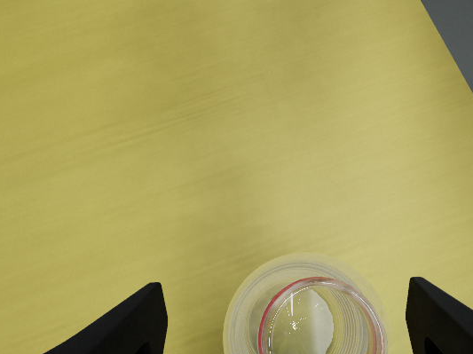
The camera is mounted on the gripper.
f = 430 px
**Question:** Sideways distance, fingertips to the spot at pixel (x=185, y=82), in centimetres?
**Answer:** left 8.4 cm

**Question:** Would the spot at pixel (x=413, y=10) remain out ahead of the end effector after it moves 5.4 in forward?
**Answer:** yes

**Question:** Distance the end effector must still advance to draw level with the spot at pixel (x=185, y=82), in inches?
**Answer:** about 11.1 in

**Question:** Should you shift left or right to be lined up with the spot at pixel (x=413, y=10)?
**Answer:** right

